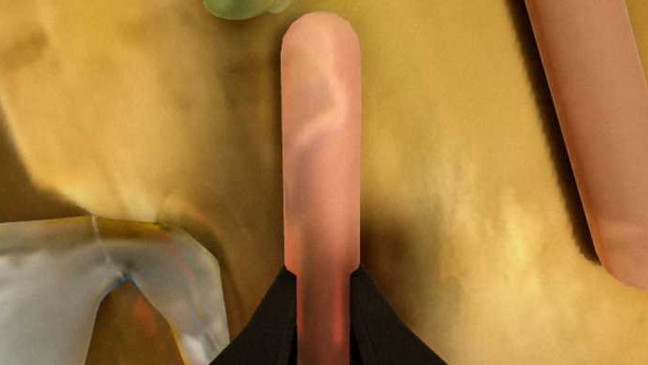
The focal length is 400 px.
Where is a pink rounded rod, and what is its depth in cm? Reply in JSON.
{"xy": [326, 177], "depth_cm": 8.8}
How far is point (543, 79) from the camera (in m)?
0.106
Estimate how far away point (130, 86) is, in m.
0.120
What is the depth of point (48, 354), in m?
0.104
